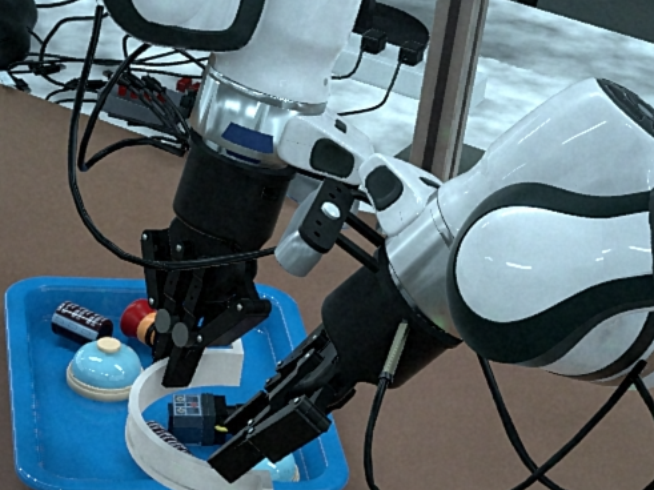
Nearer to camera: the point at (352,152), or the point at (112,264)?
point at (352,152)
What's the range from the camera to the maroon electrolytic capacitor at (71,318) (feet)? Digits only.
5.8
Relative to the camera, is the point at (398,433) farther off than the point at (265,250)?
yes
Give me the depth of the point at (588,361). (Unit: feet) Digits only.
3.6
